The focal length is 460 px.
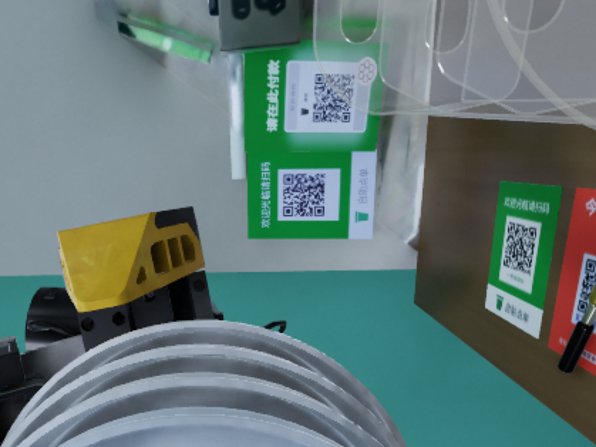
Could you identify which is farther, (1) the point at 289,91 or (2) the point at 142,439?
(1) the point at 289,91

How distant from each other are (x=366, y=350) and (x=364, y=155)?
108.6 cm

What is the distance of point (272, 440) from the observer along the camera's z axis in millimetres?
77

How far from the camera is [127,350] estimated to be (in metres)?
0.093

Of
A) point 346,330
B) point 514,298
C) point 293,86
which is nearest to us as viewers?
point 514,298

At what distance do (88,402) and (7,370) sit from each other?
6.43 inches

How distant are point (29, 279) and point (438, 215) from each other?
4.302ft

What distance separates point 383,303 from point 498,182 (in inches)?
43.96

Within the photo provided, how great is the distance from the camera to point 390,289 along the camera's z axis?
1.531 metres

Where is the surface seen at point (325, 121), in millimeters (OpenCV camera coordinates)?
(25, -117, 577)

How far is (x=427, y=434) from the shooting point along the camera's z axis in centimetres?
161.5

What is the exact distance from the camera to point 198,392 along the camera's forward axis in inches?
3.22

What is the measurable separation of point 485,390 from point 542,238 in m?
1.402

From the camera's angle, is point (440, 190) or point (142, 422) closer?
point (142, 422)

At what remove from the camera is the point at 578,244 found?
1.181ft

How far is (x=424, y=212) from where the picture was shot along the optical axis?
62.0 centimetres

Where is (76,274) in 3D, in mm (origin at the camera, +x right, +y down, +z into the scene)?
(-69, 15, 132)

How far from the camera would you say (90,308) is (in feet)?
0.408

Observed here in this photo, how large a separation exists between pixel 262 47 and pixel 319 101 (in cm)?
8.9

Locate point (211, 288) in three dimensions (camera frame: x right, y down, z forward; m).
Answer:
(-0.285, 0.211, 1.451)

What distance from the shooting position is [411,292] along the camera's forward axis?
1541mm

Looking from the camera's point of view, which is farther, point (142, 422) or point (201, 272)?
point (201, 272)

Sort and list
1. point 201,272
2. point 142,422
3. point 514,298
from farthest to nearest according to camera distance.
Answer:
point 514,298
point 201,272
point 142,422
